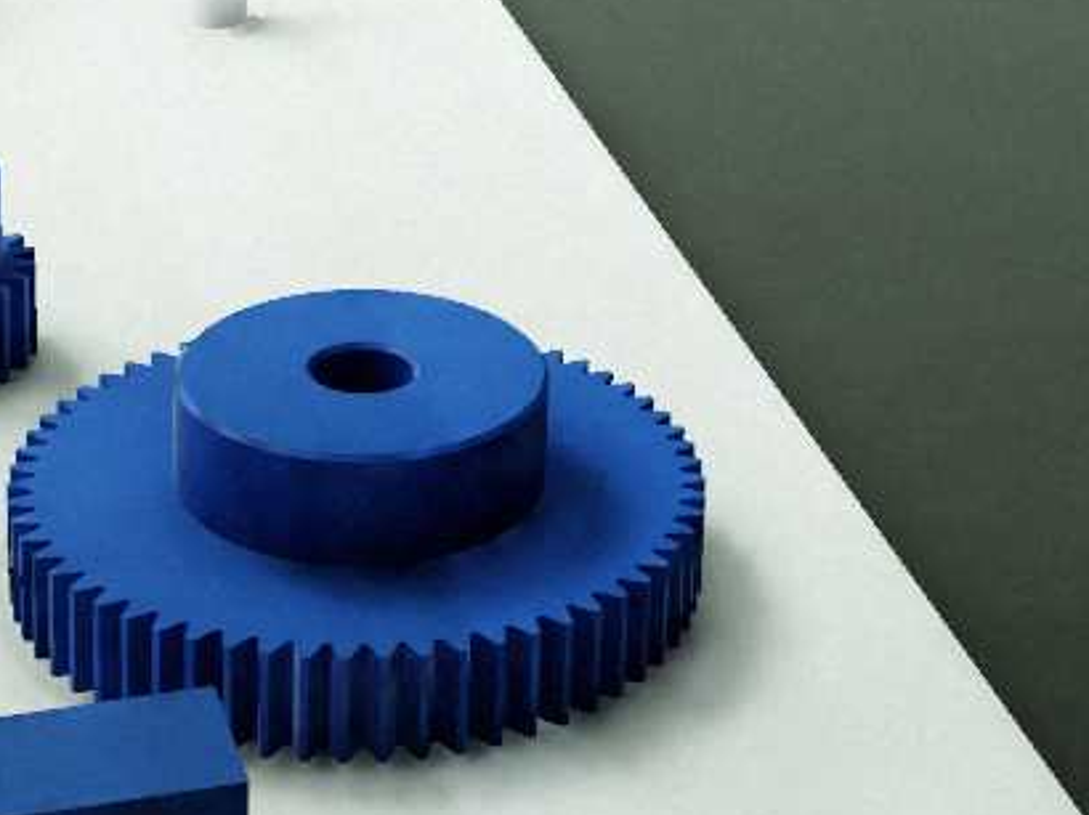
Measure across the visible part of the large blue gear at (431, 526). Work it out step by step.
True size ≈ 6.0 cm
Endpoints: (7, 526), (703, 526)
Size in pixels = 703 - 7 = 696 px
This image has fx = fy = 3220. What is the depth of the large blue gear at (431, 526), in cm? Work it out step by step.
Distance = focal length * true size / size in pixels = 3220 * 6.0 / 696 = 27.8 cm
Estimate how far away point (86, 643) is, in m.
0.27
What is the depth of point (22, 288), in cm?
32.3
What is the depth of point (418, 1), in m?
0.43
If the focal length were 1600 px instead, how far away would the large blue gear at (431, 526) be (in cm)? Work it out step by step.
Distance = focal length * true size / size in pixels = 1600 * 6.0 / 696 = 13.8 cm
